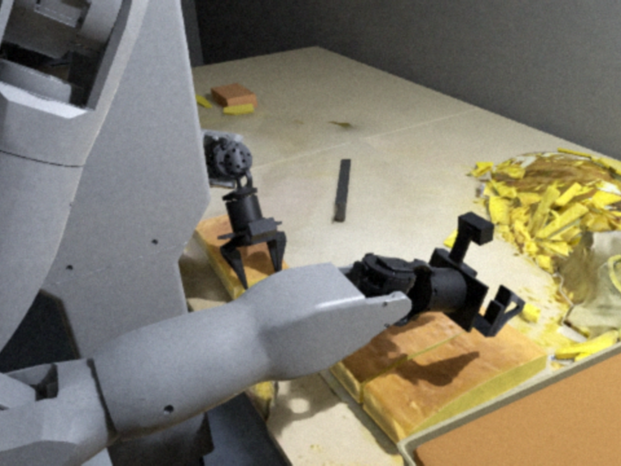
[INFO] farthest of the long dark knife at 343,179 and the spot at pixel 421,320: The long dark knife at 343,179
[INFO] the spot at pixel 401,174 vs the orange-brown block at 237,96 nearer camera: The spot at pixel 401,174
[INFO] point-to-point distance the orange-brown block at 237,96–the long dark knife at 343,179: 66 cm
[INFO] line length the spot at pixel 408,420 to the spot at pixel 421,320: 20 cm
